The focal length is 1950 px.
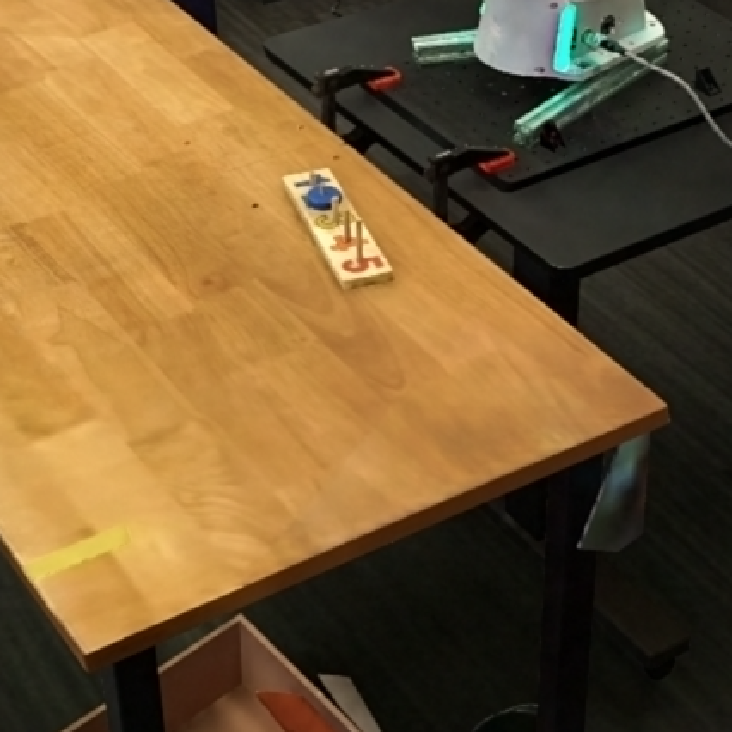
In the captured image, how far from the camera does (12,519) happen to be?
1699 mm

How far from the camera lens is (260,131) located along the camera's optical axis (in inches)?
87.96

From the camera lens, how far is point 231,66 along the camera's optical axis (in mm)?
2362

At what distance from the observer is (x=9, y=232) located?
6.789 feet

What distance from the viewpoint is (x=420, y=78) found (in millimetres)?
2300

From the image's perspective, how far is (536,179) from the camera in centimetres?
212.5

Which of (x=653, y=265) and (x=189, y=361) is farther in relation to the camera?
(x=653, y=265)

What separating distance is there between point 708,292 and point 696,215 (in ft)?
4.20

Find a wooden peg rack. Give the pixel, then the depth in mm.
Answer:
(342, 237), 2029 mm

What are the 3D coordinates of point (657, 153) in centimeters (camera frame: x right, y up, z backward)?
(32.7, 23.8, -217.6)

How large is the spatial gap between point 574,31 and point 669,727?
0.93 meters

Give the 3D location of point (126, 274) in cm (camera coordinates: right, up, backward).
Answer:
(-24.5, 9.4, -200.3)

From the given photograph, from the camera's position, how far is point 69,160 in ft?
7.18

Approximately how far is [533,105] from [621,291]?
1136 millimetres

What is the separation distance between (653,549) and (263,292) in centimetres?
104.2

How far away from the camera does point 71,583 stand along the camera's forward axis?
5.356 feet

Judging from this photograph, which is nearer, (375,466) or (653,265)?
(375,466)
